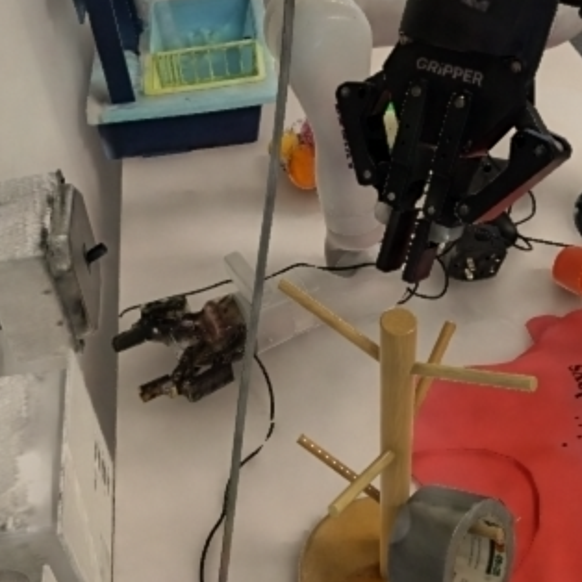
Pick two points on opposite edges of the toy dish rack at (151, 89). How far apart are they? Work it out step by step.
Real size ≈ 18.3 cm
Opposite edges: (144, 75), (263, 60)
Size in the image = sqrt((263 - 144)^2 + (75 - 60)^2) = 120 px
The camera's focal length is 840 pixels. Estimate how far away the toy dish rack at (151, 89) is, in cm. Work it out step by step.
Depth = focal length * real size / size in the image = 840 * 18.3 / 120 = 128.1 cm
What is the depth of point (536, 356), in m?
0.888
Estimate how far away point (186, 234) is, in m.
1.177
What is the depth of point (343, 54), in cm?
75.5
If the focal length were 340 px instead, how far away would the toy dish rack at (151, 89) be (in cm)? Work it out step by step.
Depth = focal length * real size / size in the image = 340 * 18.3 / 120 = 51.9 cm
